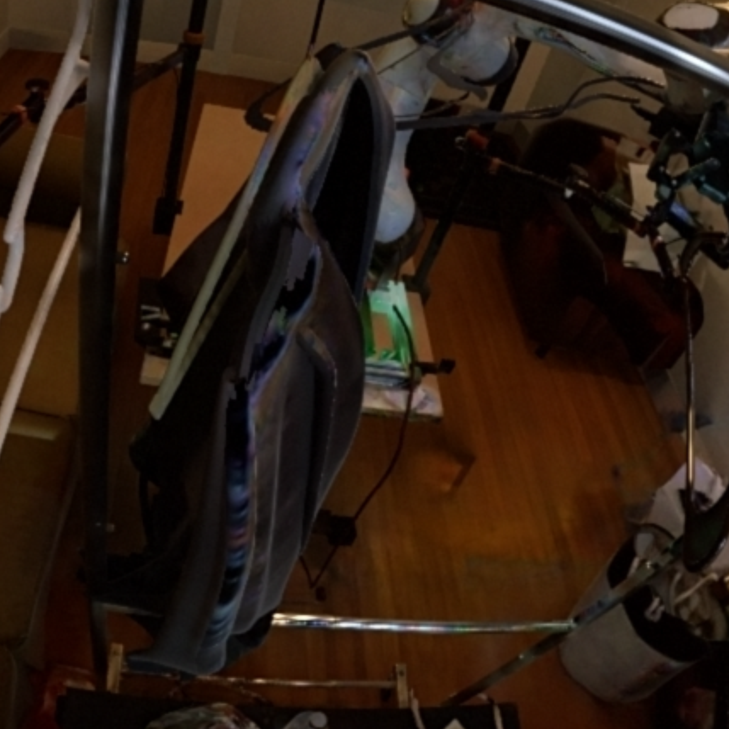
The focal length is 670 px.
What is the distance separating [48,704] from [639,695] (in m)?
1.663

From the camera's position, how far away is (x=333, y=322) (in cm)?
35.0

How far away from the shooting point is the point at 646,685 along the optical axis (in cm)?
169.7

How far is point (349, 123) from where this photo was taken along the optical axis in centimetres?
54.3

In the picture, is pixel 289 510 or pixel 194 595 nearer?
pixel 194 595

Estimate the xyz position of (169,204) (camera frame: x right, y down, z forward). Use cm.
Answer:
(-47.9, -39.4, 155.9)

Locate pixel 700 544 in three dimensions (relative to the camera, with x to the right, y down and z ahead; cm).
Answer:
(19.3, 10.3, 34.0)

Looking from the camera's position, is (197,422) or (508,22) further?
(508,22)

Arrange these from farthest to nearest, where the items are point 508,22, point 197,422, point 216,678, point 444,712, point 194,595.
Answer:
point 216,678 > point 444,712 > point 508,22 > point 197,422 > point 194,595

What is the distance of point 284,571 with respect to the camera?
0.536 meters

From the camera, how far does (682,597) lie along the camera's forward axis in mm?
1662

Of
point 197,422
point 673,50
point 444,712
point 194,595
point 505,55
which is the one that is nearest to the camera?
point 673,50

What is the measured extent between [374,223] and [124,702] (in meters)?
1.008

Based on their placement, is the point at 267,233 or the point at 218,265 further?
the point at 267,233

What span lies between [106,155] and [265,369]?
14.3cm

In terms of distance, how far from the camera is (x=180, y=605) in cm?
42.0

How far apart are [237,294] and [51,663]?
134.2 centimetres

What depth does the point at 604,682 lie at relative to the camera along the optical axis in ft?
5.735

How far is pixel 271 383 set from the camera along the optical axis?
308 mm

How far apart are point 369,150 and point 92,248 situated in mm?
187

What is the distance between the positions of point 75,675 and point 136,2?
1.580 metres

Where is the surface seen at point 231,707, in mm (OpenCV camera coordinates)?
(-225, 624, 1081)

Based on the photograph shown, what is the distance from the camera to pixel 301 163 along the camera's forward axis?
329 mm
